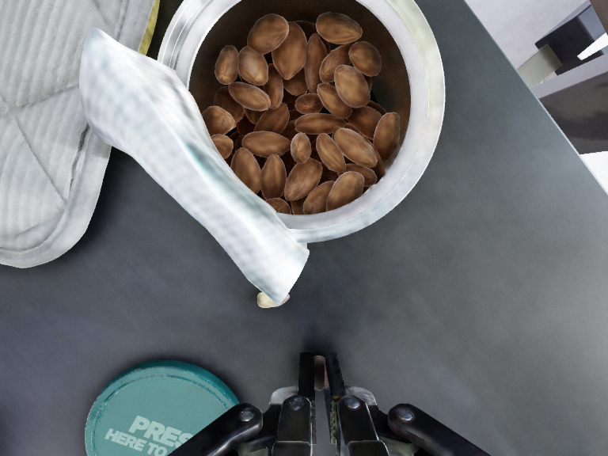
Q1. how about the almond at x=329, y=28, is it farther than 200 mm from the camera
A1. No.

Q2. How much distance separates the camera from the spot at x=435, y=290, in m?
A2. Roughly 0.160 m.

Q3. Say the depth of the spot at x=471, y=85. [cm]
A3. Roughly 14.8 cm.

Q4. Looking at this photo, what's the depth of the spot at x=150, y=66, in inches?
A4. Roughly 3.2 in.

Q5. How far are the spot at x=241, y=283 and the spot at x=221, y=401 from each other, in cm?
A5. Roughly 6.3 cm.

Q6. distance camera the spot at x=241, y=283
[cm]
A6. Roughly 15.9 cm.

